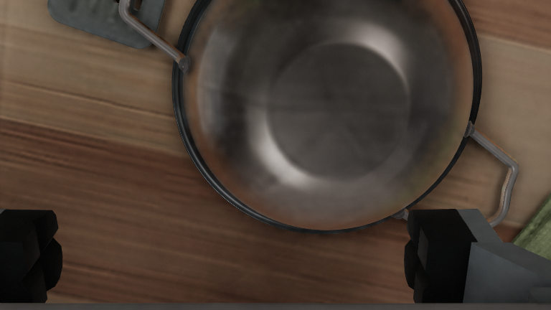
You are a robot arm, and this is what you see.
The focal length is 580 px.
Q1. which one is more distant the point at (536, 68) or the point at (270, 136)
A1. the point at (536, 68)

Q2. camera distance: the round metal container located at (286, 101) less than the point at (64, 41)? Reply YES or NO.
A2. YES

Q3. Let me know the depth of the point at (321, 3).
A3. 15.1 centimeters

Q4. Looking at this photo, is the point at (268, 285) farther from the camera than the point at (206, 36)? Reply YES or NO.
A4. YES

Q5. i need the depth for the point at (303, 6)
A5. 15.1 centimeters

